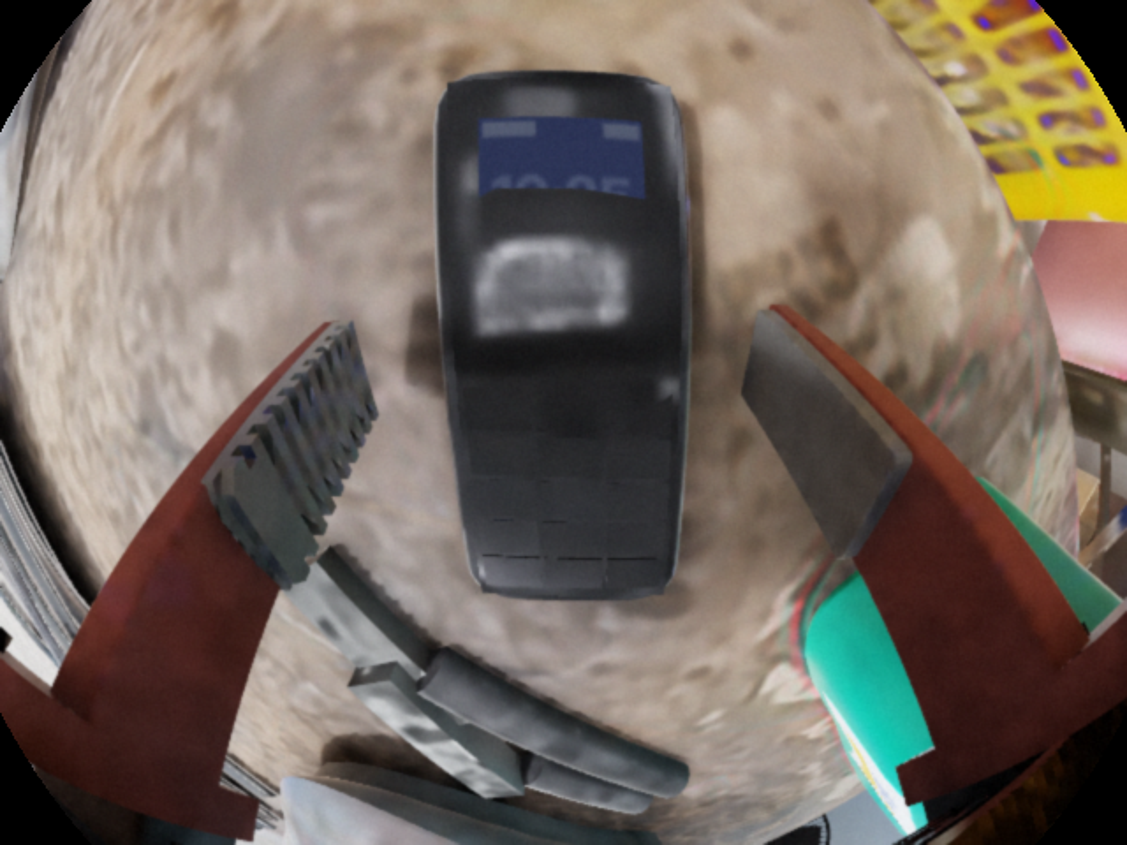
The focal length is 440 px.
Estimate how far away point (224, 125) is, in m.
0.071
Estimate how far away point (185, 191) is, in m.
0.075
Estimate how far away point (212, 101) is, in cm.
6.8
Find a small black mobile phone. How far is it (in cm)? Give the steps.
Pixel: (560, 405)
Opposite edges: (440, 335), (692, 335)
Size in pixels = 692 − 440 = 252 px
Actual size ≈ 4.6 cm
Distance = focal length × actual size ÷ size in pixels = 440 × 4.6 ÷ 252 = 8.0 cm
